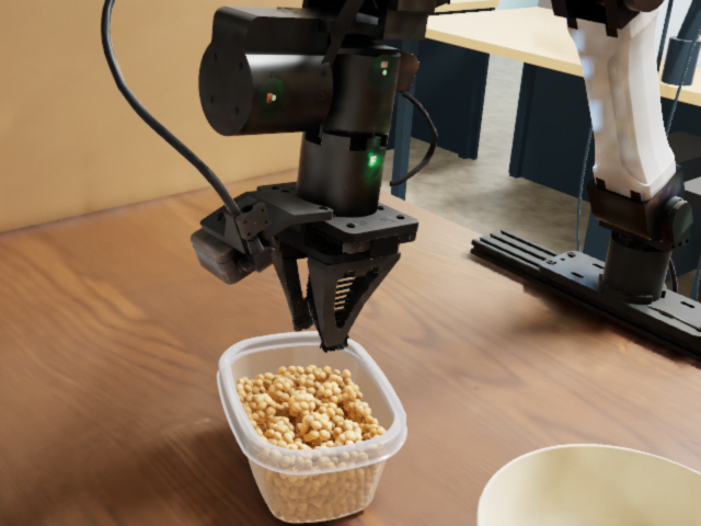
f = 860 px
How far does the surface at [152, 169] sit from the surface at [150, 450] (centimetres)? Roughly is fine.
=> about 55 centimeters
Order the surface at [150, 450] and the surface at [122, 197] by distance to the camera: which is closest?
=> the surface at [150, 450]
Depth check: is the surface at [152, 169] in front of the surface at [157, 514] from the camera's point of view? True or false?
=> false
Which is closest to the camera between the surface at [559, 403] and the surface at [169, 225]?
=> the surface at [559, 403]
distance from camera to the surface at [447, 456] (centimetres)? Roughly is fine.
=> about 69 centimeters
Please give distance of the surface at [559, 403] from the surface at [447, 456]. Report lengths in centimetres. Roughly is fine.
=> about 14 centimeters
